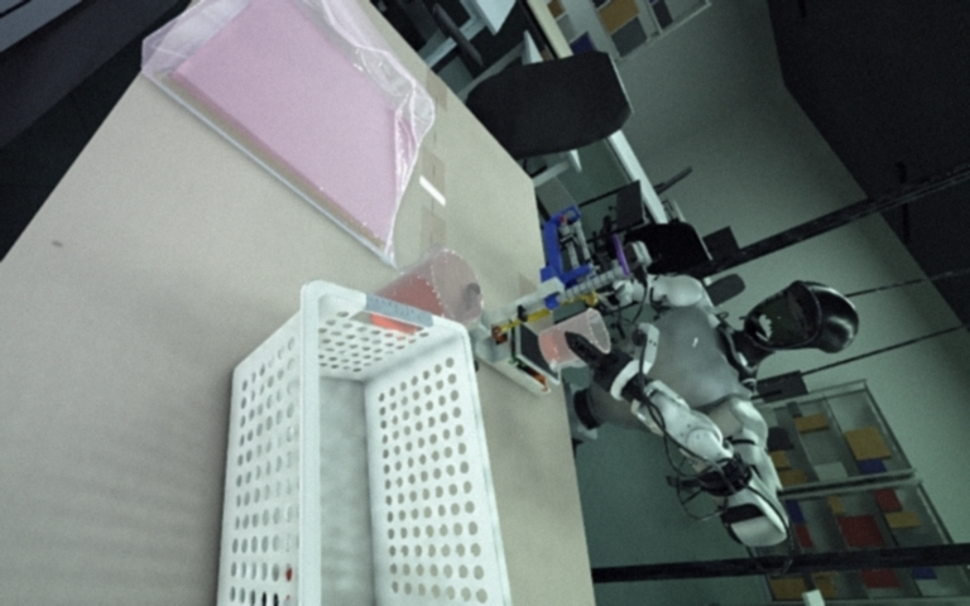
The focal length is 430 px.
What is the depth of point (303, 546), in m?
0.237
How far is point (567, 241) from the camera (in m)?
0.689
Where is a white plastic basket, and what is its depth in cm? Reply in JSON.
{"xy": [294, 456], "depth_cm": 28.1}
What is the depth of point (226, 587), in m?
0.306
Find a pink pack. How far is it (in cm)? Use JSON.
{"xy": [327, 67], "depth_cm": 63.1}
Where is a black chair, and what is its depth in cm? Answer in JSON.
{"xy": [567, 90], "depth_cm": 150.4}
